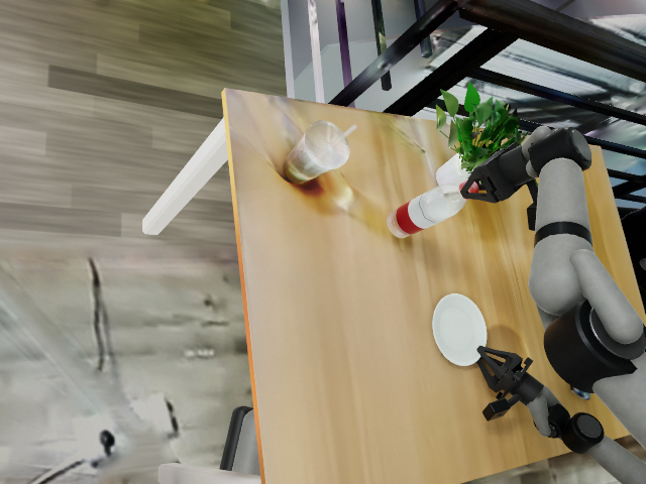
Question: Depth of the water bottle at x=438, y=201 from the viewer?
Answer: Depth: 103.2 centimetres.

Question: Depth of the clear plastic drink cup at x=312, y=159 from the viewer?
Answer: Depth: 101.0 centimetres.

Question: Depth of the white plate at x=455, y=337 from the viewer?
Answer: Depth: 121.3 centimetres.

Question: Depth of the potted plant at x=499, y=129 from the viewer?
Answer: Depth: 120.2 centimetres.

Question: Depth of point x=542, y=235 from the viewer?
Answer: Depth: 66.4 centimetres.

